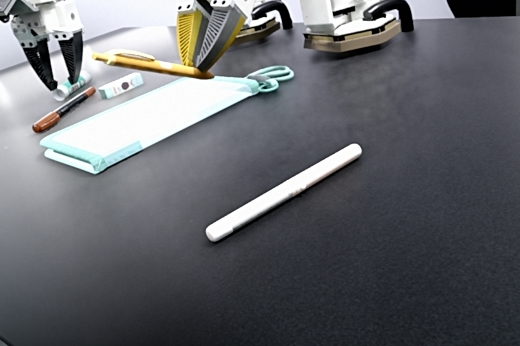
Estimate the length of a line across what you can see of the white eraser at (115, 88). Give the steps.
True size: about 6.0 cm
Endpoints: (100, 95), (141, 77)
Apparent size = sqrt((141 - 100)^2 + (95 - 77)^2) = 45 px
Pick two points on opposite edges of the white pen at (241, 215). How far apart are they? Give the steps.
True size: about 6.8 cm
Endpoints: (207, 236), (290, 188)
Apparent size = sqrt((290 - 207)^2 + (236 - 188)^2) = 96 px
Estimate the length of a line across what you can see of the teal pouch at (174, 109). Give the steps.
True size: about 27.1 cm
Endpoints: (58, 160), (276, 66)
Apparent size = sqrt((276 - 58)^2 + (160 - 66)^2) = 237 px
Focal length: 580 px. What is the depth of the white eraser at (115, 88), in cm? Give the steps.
Depth = focal length * true size / apparent size = 580 * 6.0 / 45 = 77.3 cm
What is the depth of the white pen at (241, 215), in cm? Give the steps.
Depth = focal length * true size / apparent size = 580 * 6.8 / 96 = 41.1 cm
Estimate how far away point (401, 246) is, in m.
0.337
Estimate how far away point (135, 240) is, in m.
0.405
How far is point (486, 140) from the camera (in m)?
0.438
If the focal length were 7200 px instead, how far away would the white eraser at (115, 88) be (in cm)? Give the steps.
Depth = focal length * true size / apparent size = 7200 * 6.0 / 45 = 960.0 cm
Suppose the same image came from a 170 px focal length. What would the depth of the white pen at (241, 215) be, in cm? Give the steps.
Depth = focal length * true size / apparent size = 170 * 6.8 / 96 = 12.0 cm
